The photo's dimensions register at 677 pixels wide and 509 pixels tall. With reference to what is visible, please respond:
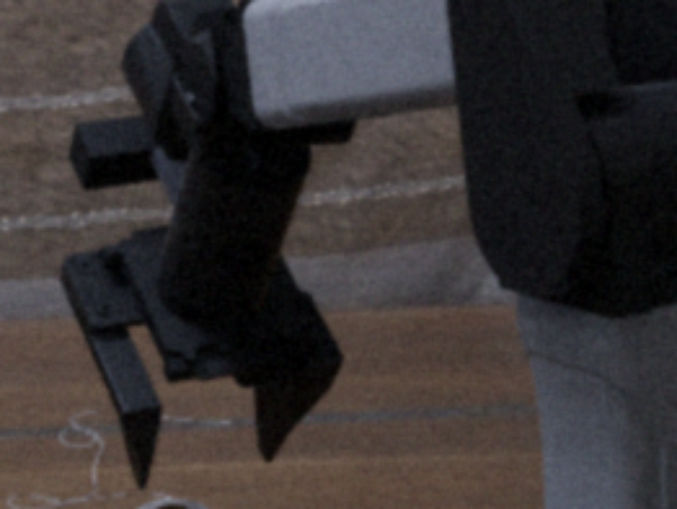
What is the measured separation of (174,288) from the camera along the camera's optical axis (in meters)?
0.890

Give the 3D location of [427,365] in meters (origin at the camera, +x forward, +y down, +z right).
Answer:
(1.510, 0.094, 0.075)

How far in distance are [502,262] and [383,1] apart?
13.5 cm

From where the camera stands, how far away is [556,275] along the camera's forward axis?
0.567m

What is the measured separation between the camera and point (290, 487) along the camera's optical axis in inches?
50.13

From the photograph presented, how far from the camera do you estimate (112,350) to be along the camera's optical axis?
2.972ft

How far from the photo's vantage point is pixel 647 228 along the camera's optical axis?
1.857 ft

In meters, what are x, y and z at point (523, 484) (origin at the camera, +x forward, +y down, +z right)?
(1.285, 0.165, 0.132)

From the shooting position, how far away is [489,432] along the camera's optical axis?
137.4 cm

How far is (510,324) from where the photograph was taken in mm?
1612

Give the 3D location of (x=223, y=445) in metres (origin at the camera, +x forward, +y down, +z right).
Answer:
(1.342, 0.145, -0.087)

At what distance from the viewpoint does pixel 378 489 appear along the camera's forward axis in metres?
1.272

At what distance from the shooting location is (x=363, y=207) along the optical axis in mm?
1630
